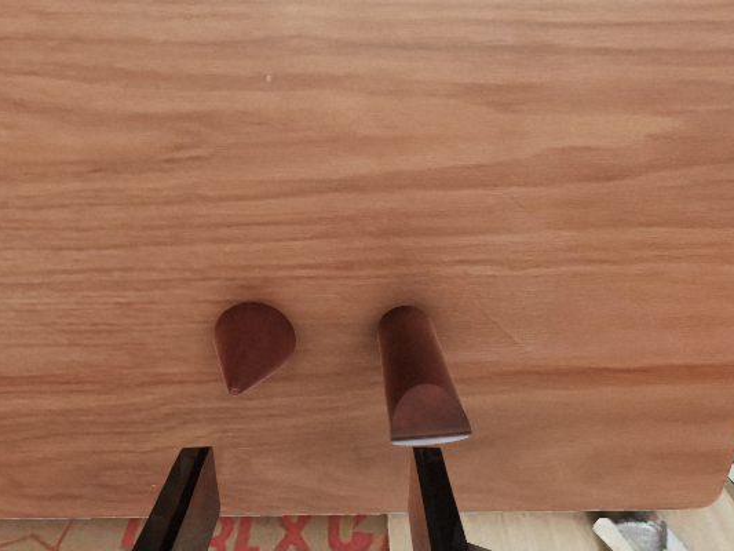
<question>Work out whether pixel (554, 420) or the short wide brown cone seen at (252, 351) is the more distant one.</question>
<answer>pixel (554, 420)</answer>
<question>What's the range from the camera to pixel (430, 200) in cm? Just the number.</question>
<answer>20</answer>
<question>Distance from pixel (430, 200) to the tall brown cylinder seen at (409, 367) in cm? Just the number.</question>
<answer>7</answer>
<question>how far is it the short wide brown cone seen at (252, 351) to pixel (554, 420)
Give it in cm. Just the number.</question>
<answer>16</answer>
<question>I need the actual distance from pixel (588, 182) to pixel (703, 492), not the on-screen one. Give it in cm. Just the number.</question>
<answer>20</answer>
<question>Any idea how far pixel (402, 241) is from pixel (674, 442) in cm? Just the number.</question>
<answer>19</answer>
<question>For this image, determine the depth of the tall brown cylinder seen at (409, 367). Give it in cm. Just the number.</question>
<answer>17</answer>
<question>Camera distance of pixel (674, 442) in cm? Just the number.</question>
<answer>25</answer>
